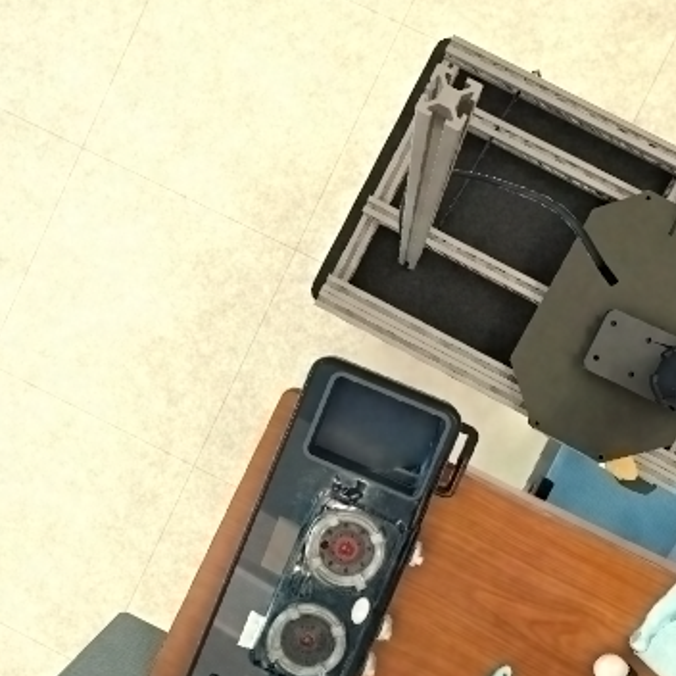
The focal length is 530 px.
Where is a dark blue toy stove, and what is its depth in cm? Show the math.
Location: (283, 625)
Endpoints: (240, 541), (389, 605)
Size in the image = sqrt((389 - 240)^2 + (605 - 541)^2) = 162 px
Actual size: about 17.7 cm
Distance from the camera = focal length * actual size / size in the image = 530 * 17.7 / 162 = 57.9 cm
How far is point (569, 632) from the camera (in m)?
0.60
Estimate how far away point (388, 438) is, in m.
0.60
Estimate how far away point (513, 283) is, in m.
0.59
